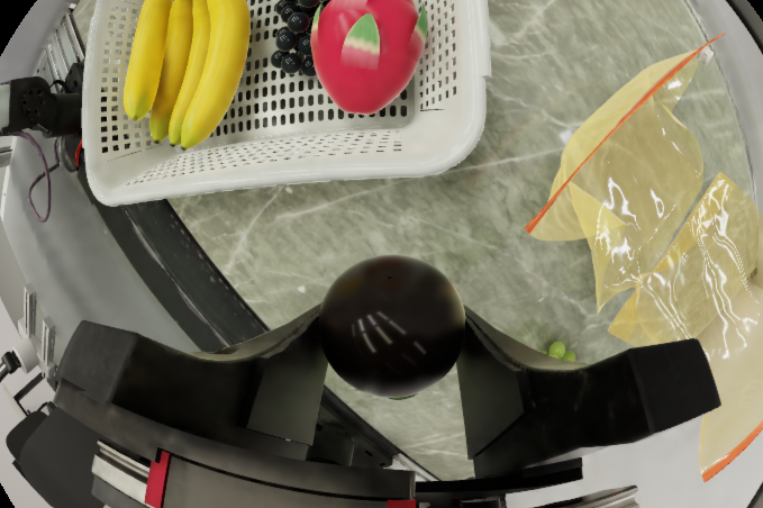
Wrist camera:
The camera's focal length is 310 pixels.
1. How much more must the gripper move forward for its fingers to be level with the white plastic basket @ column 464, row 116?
Roughly 0.095 metres
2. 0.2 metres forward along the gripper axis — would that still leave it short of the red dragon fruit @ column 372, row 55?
No
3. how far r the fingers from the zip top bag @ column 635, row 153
Roughly 0.318 metres
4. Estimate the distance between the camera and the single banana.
Roughly 0.168 metres
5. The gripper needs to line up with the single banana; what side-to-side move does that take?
0.241 metres to the left
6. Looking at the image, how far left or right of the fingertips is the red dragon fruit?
0.018 metres to the left
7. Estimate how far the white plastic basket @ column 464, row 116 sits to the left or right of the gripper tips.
0.039 metres to the right
